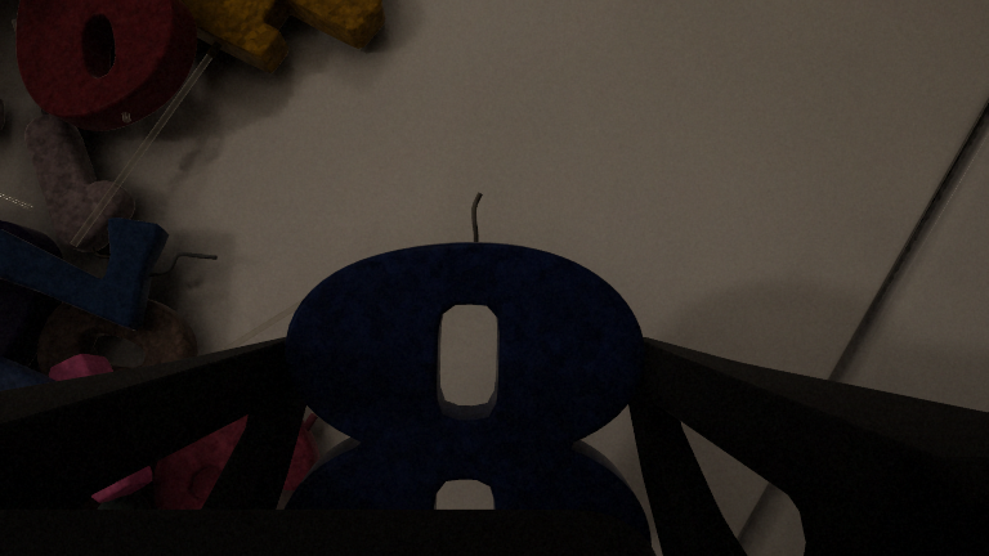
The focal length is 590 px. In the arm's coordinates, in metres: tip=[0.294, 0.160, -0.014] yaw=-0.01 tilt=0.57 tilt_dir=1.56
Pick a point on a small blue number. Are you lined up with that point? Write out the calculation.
Small blue number: at (49, 270)
Where the gripper would land: (477, 374)
Offset right in the image ~ -0.122 m
Offset up in the image ~ 0.029 m
Image right, in the arm's axes = (cos(yaw), sin(yaw)) = (cos(-0.01), sin(-0.01)) = (1.000, -0.010)
Image up, in the arm's axes = (-sin(yaw), cos(yaw)) = (0.010, 1.000)
Move = offset right * image right + offset up * image up = -0.122 * (1.000, -0.010) + 0.029 * (0.010, 1.000) = (-0.122, 0.030) m
Goal = tip + move = (0.294, 0.160) + (-0.122, 0.030) = (0.172, 0.190) m
Distance to move = sqrt((-0.122)**2 + 0.030**2) = 0.126 m
Lined up (within 0.02 m)? 0.126 >= 0.02, so no
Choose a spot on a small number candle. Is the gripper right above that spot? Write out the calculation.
Small number candle: at (81, 191)
Where the gripper would land: (477, 374)
Offset right in the image ~ -0.126 m
Offset up in the image ~ 0.057 m
Image right, in the arm's axes = (cos(yaw), sin(yaw)) = (cos(-0.01), sin(-0.01)) = (1.000, -0.010)
Image up, in the arm's axes = (-sin(yaw), cos(yaw)) = (0.010, 1.000)
Move = offset right * image right + offset up * image up = -0.126 * (1.000, -0.010) + 0.057 * (0.010, 1.000) = (-0.125, 0.058) m
Goal = tip + move = (0.294, 0.160) + (-0.125, 0.058) = (0.169, 0.218) m
Distance to move = sqrt((-0.125)**2 + 0.058**2) = 0.138 m
Lined up (within 0.02 m)? 0.138 >= 0.02, so no
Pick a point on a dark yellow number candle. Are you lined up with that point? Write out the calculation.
Dark yellow number candle: at (240, 32)
Where the gripper would land: (477, 374)
Offset right in the image ~ -0.078 m
Offset up in the image ~ 0.109 m
Image right, in the arm's axes = (cos(yaw), sin(yaw)) = (cos(-0.01), sin(-0.01)) = (1.000, -0.010)
Image up, in the arm's axes = (-sin(yaw), cos(yaw)) = (0.010, 1.000)
Move = offset right * image right + offset up * image up = -0.078 * (1.000, -0.010) + 0.109 * (0.010, 1.000) = (-0.077, 0.110) m
Goal = tip + move = (0.294, 0.160) + (-0.077, 0.110) = (0.217, 0.270) m
Distance to move = sqrt((-0.077)**2 + 0.110**2) = 0.134 m
Lined up (within 0.02 m)? 0.134 >= 0.02, so no
